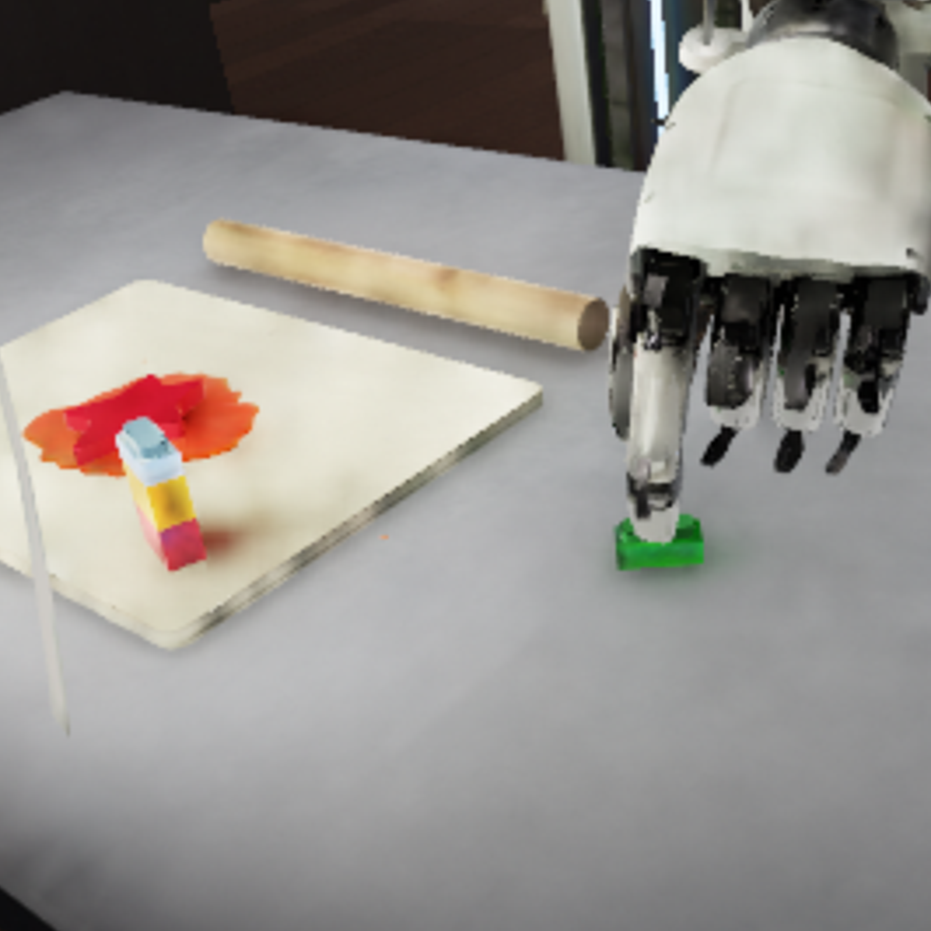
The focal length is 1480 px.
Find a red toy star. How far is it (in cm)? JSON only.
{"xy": [166, 397], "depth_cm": 68.5}
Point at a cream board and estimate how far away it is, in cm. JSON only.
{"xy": [292, 477], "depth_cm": 63.0}
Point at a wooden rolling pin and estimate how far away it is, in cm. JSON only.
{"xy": [250, 250], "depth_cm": 84.3}
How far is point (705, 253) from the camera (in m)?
0.437
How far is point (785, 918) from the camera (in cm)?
39.9
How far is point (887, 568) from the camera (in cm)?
52.7
